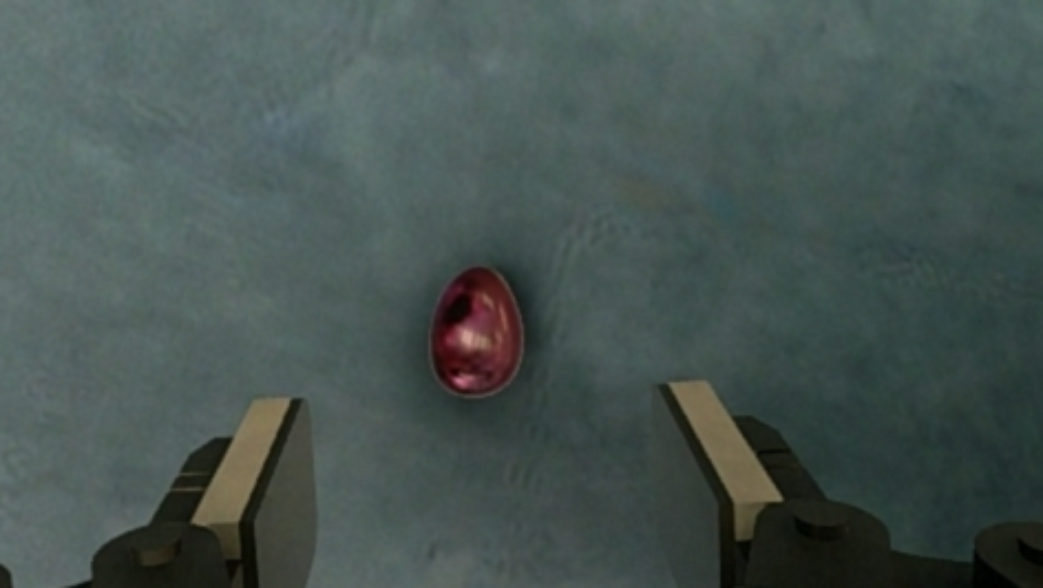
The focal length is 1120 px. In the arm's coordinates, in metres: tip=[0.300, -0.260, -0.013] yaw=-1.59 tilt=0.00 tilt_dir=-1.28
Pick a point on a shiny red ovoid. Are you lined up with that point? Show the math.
Shiny red ovoid: pixel (473, 317)
Where the gripper would land: (477, 357)
Error right in the picture ≈ 0.000 m
Error up in the picture ≈ 0.006 m
Picture right, in the arm's axes = (cos(yaw), sin(yaw)) = (cos(-1.59), sin(-1.59)) = (-0.019, -1.000)
Picture up, in the arm's axes = (-sin(yaw), cos(yaw)) = (1.000, -0.019)
Move = error right × picture right + error up × picture up = 0.000 × (-0.019, -1.000) + 0.006 × (1.000, -0.019) = (0.006, 0.000) m
Target = tip + move = (0.300, -0.260) + (0.006, 0.000) = (0.306, -0.260) m
Distance to move = √(0.006² + 0.000²) = 0.006 m
Lined up (within 0.02 m)? 0.006 < 0.02, so yes
